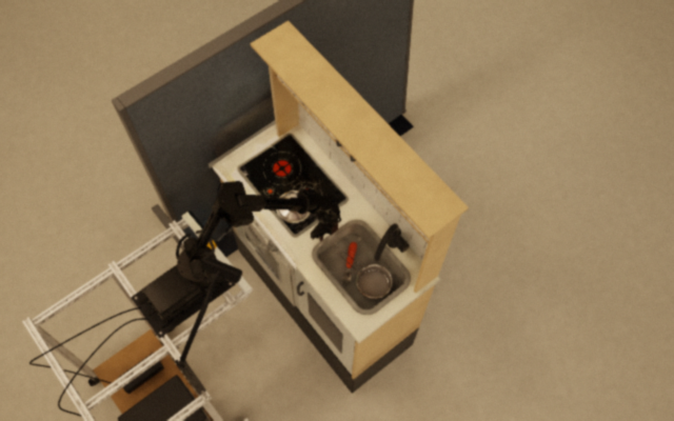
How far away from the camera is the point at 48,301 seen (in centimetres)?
263.4

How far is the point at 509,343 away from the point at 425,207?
119.2cm

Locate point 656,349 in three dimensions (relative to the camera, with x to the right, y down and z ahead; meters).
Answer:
(1.119, 0.488, 2.577)

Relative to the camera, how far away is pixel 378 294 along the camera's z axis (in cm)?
200.7

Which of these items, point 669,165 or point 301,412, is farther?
point 669,165

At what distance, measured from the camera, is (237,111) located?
2.252 meters

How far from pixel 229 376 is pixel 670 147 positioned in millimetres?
1930

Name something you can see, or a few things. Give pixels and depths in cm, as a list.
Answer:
- silver pot (367,282): 202.1 cm

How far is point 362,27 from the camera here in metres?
2.373

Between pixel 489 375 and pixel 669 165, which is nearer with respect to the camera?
pixel 489 375

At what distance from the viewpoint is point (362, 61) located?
8.256 feet

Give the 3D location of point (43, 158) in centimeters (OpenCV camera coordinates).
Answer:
(-115.1, -20.5, 288.9)

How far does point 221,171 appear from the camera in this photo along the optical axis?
2.097 m

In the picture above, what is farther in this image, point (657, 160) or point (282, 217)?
point (657, 160)

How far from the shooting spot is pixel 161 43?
313.8 cm

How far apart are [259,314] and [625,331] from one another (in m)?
1.296

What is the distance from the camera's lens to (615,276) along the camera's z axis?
8.844 feet

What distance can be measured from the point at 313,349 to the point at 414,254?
742 mm
